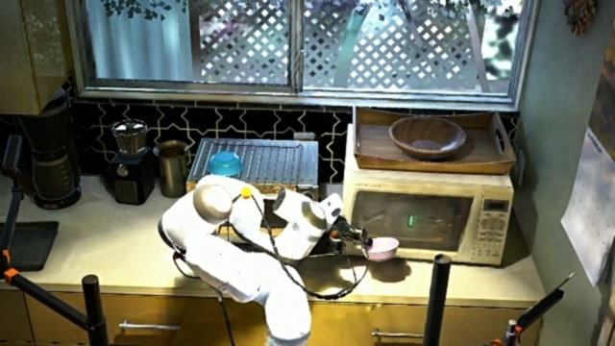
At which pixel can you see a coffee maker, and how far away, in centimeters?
(57, 146), 251.1 centimeters

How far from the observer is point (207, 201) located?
167.3 centimetres

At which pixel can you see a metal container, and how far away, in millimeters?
(174, 176), 2627 millimeters

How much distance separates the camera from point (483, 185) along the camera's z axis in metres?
2.211

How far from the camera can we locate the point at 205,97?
2657 millimetres

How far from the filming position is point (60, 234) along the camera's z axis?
246.7 centimetres

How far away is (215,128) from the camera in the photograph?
8.795ft

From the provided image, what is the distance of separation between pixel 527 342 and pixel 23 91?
5.782 feet

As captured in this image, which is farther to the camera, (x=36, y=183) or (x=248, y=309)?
(x=36, y=183)

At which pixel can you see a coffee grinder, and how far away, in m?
(132, 175), 2.560 m

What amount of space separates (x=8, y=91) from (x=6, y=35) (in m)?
0.185

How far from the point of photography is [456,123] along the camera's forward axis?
2526 mm

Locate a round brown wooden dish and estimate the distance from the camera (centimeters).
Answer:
[426, 138], 243.2 centimeters

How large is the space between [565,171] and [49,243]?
1.630 metres

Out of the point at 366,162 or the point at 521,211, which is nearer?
the point at 366,162

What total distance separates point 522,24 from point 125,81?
1.447 m

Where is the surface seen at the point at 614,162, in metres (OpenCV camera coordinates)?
(0.724, -0.024, 1.709)

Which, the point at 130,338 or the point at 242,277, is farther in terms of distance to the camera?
the point at 130,338

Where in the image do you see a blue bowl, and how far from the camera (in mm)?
[216,164], 2312 mm

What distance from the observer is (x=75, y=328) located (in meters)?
2.338

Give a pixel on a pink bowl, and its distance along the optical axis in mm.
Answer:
(381, 249), 2246 mm

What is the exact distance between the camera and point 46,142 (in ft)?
8.126

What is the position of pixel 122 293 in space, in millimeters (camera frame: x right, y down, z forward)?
(-576, 375, 2256)
